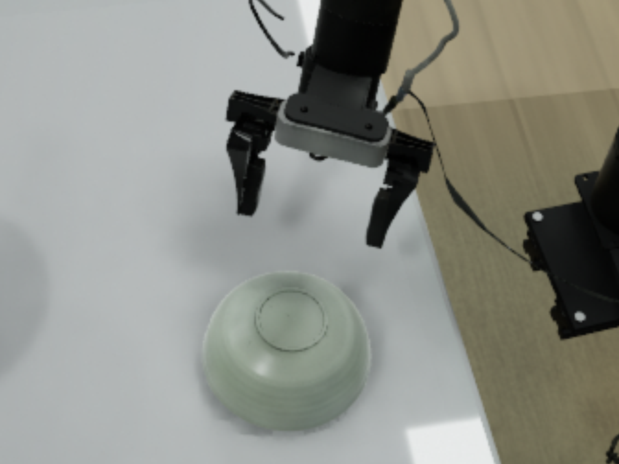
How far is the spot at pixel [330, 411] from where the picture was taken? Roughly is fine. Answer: 86 centimetres
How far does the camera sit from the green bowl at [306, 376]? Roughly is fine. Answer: 83 centimetres
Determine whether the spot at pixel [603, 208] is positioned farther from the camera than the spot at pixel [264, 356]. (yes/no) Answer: Yes
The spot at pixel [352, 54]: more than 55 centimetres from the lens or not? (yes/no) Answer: Yes
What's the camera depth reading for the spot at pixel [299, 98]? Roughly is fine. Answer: 78 centimetres
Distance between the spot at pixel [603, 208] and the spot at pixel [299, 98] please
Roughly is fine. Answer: 32 centimetres
